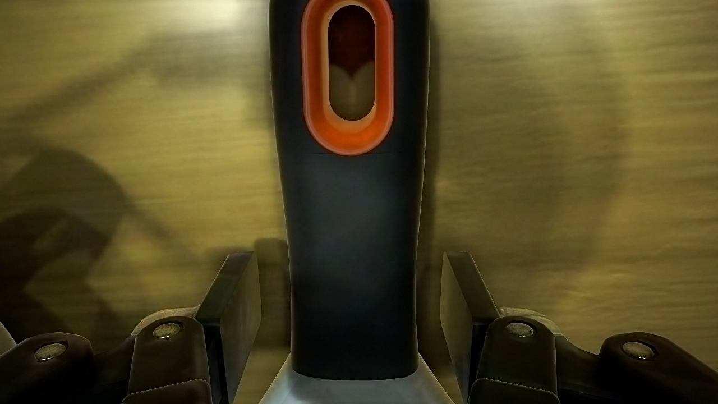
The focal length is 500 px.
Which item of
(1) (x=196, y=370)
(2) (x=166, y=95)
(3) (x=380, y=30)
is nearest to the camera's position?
(1) (x=196, y=370)

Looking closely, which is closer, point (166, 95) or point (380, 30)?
point (380, 30)

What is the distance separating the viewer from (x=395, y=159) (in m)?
0.110

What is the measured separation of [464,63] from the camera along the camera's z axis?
0.428 feet

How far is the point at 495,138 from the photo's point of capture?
0.136 m

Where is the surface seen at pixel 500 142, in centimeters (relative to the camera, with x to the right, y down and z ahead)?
(3.9, -1.6, 13.6)

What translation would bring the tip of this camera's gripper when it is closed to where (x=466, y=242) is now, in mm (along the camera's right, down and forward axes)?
(34, -10, 5)

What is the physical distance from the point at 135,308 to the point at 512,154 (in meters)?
0.122

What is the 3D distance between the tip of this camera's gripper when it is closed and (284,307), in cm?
2.6

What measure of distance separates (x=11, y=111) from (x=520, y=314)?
0.141 m

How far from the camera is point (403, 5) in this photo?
104mm

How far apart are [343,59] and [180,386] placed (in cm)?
9.0

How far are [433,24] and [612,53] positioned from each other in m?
0.047

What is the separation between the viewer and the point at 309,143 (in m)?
0.110

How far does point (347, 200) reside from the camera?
11.2cm

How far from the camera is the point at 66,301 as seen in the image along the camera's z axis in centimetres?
15.3

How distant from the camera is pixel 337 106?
0.441 feet

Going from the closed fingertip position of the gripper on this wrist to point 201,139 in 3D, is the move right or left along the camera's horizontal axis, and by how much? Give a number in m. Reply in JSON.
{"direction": "left", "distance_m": 0.041}

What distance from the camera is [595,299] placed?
5.91 inches

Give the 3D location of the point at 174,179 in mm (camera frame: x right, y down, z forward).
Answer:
(-52, -6, 141)

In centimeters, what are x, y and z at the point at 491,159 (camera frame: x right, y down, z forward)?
(3.7, -1.2, 13.8)

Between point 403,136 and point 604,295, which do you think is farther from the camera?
point 604,295

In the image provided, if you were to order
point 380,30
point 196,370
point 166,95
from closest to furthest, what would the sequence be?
point 196,370 → point 380,30 → point 166,95

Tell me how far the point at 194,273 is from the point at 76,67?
0.065 meters

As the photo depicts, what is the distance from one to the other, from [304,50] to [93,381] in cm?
7.5

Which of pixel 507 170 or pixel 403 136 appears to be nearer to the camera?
pixel 403 136

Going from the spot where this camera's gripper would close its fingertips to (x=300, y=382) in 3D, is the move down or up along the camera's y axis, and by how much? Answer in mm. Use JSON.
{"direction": "down", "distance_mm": 25}
